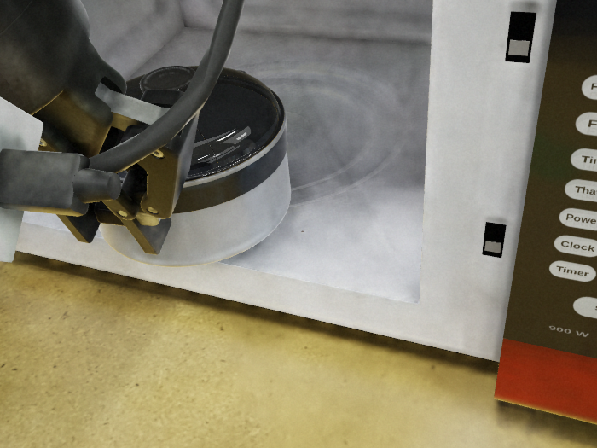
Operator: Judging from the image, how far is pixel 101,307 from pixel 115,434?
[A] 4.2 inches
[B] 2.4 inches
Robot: [A]
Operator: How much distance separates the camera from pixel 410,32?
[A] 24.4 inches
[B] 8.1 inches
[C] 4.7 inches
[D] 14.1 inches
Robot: [A]
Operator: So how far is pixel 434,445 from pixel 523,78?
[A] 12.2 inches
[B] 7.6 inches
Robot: [B]
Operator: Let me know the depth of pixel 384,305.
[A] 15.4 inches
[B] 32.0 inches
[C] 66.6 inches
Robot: [A]
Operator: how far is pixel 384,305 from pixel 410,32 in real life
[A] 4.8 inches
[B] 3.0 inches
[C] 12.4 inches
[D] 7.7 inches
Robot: [C]
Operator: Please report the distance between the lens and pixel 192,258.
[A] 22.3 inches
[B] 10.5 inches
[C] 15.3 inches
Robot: [C]
